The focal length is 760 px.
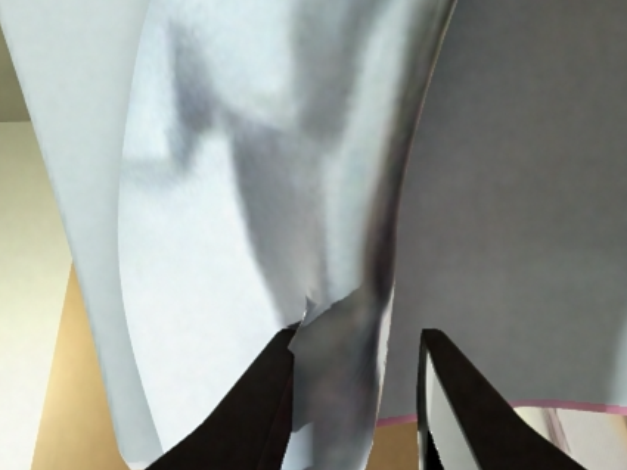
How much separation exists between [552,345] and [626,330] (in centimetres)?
1.6

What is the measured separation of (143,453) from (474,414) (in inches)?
4.61

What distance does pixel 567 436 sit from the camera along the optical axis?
1.39 m

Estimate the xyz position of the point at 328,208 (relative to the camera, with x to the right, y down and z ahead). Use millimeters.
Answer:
(2, -4, 102)

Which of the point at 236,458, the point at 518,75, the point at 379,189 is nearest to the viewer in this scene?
the point at 236,458

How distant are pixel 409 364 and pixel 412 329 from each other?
0.01m

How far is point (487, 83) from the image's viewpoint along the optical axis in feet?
0.42

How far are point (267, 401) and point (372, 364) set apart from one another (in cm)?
2.9

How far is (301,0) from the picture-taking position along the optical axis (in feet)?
0.33

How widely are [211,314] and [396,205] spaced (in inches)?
1.66

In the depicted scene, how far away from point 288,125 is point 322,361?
3.2 centimetres

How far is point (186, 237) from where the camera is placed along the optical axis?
0.419 feet

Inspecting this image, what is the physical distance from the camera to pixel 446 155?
13.7cm

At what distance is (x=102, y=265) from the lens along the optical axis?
15.3cm

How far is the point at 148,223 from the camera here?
138 mm

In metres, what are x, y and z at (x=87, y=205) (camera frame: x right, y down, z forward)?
(-0.042, -0.006, 0.145)

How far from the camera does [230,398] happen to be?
3.42 inches

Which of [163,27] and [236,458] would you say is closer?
[236,458]

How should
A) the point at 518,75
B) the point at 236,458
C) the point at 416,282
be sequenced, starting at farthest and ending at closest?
the point at 416,282 → the point at 518,75 → the point at 236,458

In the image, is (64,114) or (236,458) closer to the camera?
(236,458)

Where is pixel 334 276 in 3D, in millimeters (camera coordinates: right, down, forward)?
(3, 6, 104)

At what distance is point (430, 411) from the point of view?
0.10m

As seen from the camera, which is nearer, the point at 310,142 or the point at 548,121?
the point at 310,142
